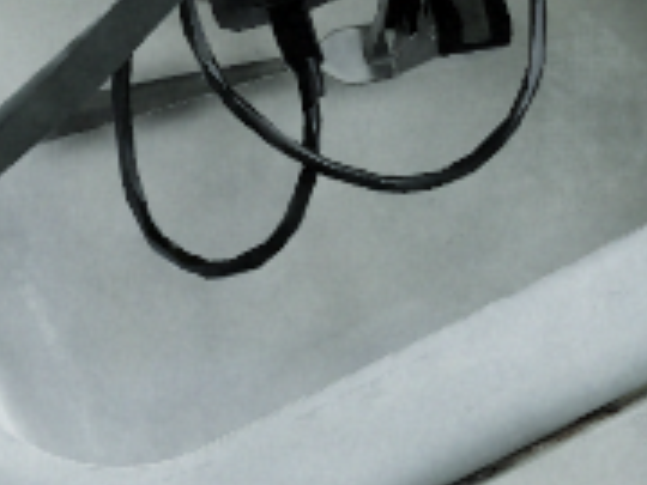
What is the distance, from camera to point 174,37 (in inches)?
41.76

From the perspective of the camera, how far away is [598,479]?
799mm

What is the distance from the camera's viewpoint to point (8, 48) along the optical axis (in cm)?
105.8

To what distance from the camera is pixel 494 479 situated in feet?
2.619

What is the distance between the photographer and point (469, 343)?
79.6 centimetres

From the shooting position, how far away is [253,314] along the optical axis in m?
1.017

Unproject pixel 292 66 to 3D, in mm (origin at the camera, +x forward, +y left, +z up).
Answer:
(808, 9, 53)

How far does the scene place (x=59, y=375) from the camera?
1004 mm

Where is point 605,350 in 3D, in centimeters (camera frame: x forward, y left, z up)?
(79.6, -8.4, -3.2)

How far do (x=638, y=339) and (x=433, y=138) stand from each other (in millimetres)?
259

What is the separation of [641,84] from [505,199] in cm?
7.3

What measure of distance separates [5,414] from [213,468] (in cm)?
19.4

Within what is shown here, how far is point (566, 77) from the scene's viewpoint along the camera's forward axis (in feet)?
3.446

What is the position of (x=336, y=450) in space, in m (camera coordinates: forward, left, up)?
(0.784, -0.004, -0.062)

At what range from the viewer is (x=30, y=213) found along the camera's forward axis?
103.2 cm
